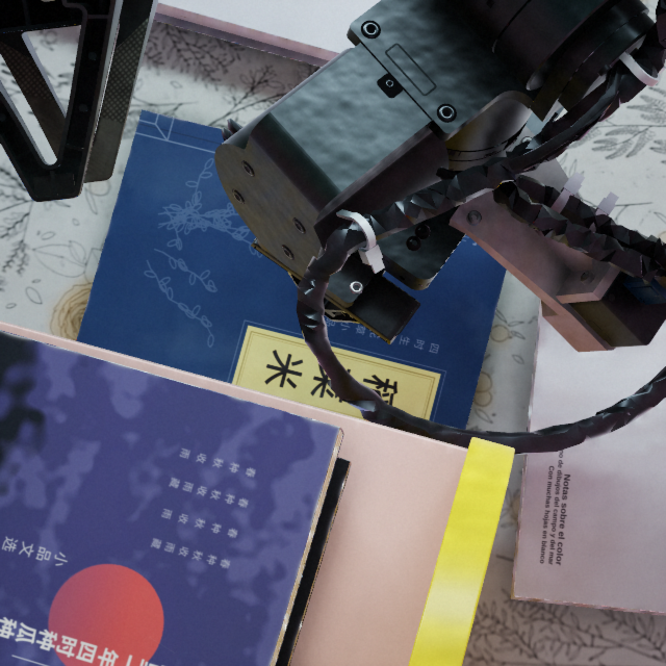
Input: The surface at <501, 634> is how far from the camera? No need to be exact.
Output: 107 cm
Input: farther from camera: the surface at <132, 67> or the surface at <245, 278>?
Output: the surface at <245, 278>
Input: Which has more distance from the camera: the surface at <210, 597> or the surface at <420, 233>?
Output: the surface at <420, 233>
